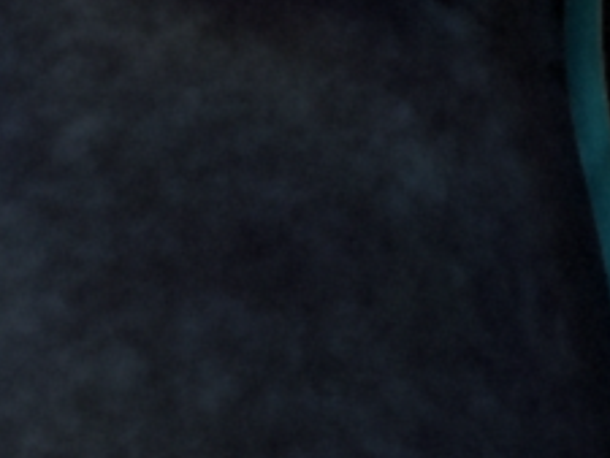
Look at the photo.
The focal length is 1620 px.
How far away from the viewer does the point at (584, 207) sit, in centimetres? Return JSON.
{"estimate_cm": 15.7}
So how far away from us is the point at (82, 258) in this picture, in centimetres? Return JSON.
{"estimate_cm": 15.2}
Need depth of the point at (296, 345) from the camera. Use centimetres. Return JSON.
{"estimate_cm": 14.8}
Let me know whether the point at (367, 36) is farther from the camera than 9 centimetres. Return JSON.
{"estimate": true}
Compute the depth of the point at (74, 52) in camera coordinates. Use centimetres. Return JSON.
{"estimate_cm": 15.9}
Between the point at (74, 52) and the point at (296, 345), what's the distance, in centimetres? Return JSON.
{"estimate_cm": 3.7}
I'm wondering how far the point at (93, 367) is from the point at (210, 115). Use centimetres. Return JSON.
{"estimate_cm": 2.6}
